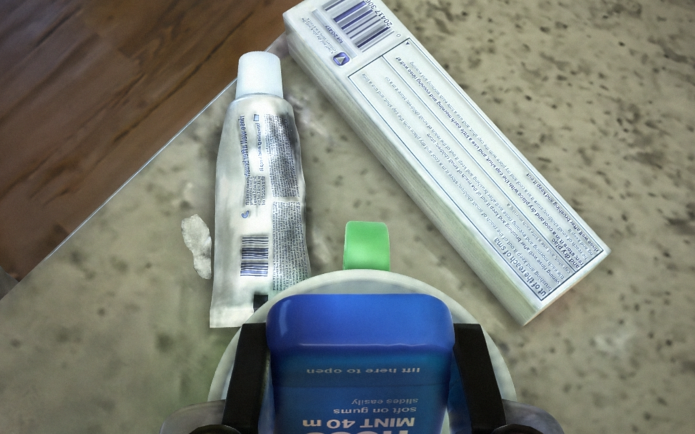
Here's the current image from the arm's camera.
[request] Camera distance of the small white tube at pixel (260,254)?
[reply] 28.6 cm
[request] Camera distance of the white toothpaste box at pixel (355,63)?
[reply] 29.1 cm
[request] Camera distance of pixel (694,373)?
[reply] 28.4 cm
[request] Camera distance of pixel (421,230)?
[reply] 30.1 cm
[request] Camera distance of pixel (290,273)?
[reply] 28.5 cm
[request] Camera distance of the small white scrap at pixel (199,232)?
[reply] 29.5 cm
